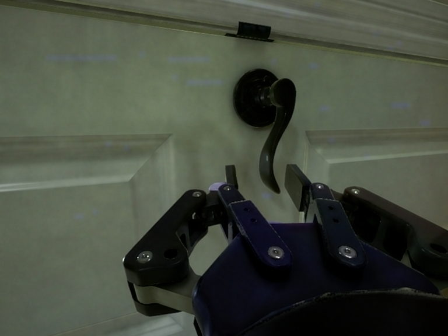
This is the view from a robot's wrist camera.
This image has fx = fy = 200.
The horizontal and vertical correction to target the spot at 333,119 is 12.3cm right and 2.4cm up.
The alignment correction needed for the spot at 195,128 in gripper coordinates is 6.1cm left and 2.6cm up.
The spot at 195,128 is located 9.4cm from the end effector's fingertips.
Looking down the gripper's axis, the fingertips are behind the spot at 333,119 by 13.0cm.
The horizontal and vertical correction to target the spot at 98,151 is 15.6cm left and 0.8cm up.
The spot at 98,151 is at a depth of 20.5cm.
